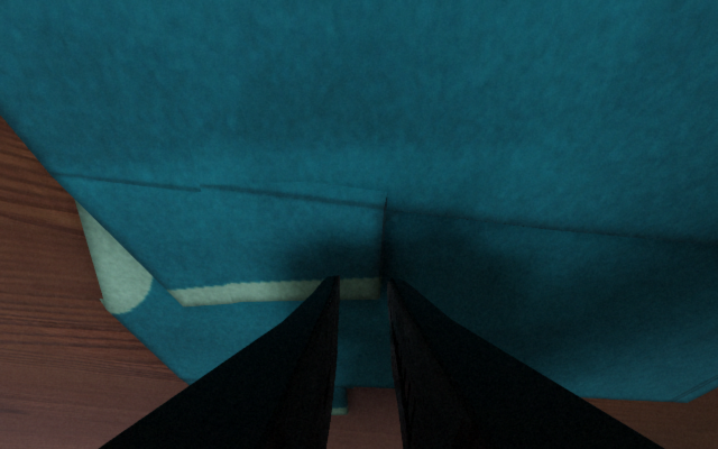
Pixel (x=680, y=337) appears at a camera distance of 15 centimetres.
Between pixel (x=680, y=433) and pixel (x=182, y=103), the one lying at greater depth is pixel (x=680, y=433).
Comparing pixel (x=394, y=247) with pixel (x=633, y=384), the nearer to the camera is pixel (x=394, y=247).
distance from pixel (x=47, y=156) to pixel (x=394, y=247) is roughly 13 centimetres
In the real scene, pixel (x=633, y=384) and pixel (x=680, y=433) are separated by 18 centimetres, point to point.
